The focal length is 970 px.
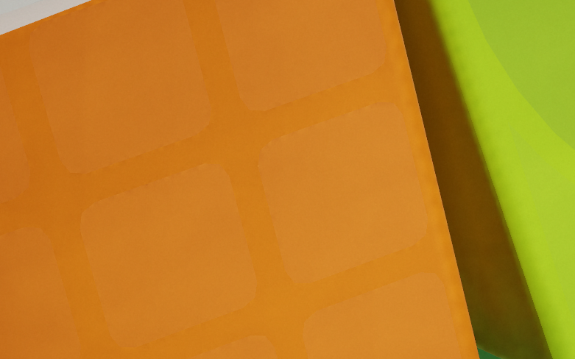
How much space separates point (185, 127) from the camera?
93 millimetres

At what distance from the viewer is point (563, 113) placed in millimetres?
104

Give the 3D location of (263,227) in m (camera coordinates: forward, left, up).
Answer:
(0.095, 0.002, -0.005)

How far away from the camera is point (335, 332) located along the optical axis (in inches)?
3.79

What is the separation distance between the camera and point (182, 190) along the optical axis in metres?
0.094

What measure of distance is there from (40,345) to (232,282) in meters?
0.019

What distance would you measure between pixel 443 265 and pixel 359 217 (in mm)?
10

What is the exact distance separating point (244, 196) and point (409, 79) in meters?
0.020

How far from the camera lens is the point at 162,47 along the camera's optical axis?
9.3 centimetres

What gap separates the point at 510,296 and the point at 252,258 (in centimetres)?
3.4

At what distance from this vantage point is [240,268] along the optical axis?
95 mm

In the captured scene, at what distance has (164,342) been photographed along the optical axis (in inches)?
3.72

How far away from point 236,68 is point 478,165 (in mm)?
30

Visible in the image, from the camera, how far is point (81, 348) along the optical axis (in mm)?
94

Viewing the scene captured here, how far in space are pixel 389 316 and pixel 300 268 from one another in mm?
10

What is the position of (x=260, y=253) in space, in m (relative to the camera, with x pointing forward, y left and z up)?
(0.095, 0.003, -0.007)

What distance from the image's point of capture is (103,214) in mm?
93

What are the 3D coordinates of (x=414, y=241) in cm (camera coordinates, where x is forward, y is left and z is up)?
(9.7, -1.3, -0.6)
